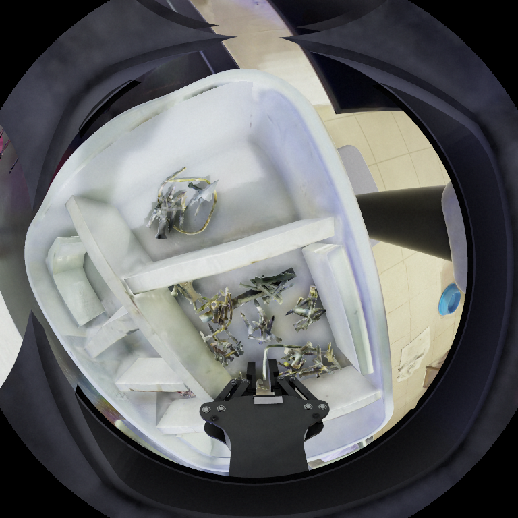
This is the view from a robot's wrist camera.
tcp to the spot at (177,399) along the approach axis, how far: 1.3cm
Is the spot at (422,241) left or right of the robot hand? right
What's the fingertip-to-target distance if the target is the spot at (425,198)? 34.3cm
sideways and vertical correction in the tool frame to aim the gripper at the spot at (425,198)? right 27.1cm, up 18.8cm
